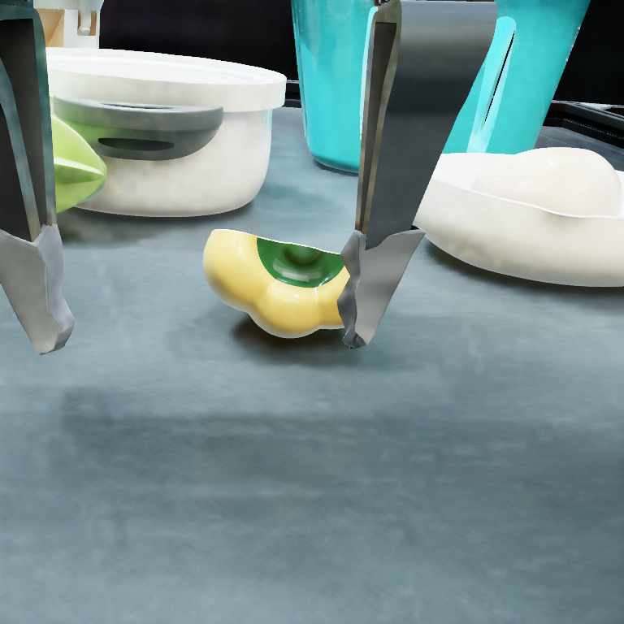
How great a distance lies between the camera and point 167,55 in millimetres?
477

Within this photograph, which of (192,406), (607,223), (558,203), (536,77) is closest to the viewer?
(192,406)

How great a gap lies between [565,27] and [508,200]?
20.2 centimetres

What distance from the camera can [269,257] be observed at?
0.889 ft

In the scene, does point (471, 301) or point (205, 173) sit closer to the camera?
point (471, 301)

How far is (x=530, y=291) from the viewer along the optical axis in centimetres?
35.6

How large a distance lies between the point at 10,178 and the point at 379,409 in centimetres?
10.0

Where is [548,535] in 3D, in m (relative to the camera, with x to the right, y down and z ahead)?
(0.046, 0.043, 0.194)

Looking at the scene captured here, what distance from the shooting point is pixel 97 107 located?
357mm

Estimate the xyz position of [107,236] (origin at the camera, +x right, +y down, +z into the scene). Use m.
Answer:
(-0.075, -0.028, 0.370)

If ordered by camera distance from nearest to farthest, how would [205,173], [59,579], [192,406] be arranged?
1. [59,579]
2. [192,406]
3. [205,173]

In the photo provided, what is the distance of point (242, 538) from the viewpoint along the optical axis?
0.182 meters

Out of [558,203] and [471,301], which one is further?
[558,203]

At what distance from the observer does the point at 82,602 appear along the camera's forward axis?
0.160 metres

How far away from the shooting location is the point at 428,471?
21.5cm

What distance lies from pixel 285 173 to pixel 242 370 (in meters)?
0.277

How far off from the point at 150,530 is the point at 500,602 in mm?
63

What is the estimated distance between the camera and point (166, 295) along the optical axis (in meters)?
0.311

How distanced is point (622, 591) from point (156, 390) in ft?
0.381

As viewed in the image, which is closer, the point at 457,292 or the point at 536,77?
the point at 457,292

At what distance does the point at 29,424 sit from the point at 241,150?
209 millimetres

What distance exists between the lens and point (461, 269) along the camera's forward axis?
0.375 m

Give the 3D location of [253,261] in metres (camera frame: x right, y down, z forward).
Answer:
(-0.015, -0.013, 0.265)
